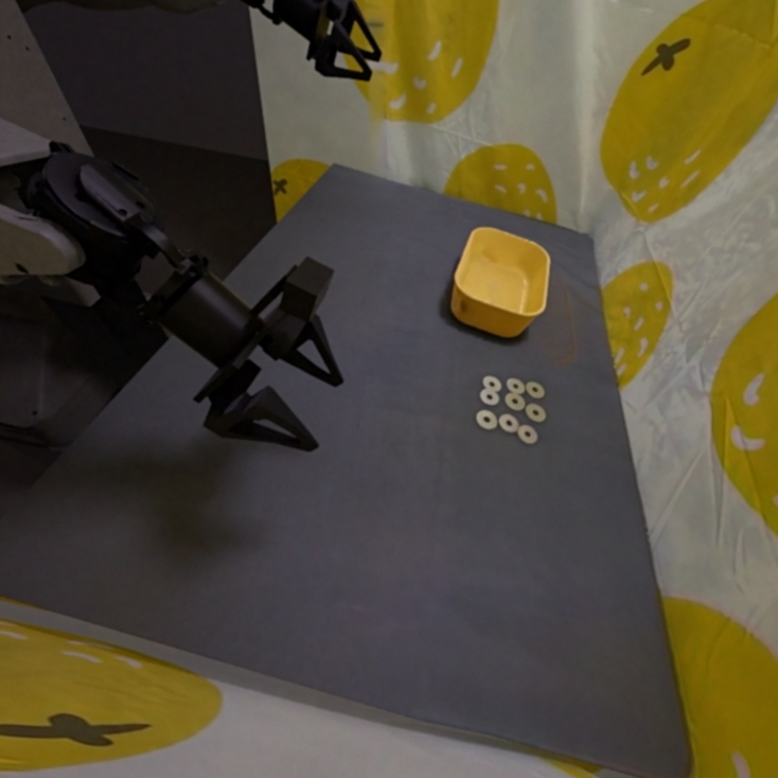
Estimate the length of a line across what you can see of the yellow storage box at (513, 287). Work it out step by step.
Real size ≈ 16.5 cm
Opposite edges: (457, 268), (545, 299)
Size in pixels = √((545 − 457)² + (299 − 268)²) = 93 px
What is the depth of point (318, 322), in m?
0.332
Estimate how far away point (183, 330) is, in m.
0.250
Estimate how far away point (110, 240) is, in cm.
21.0
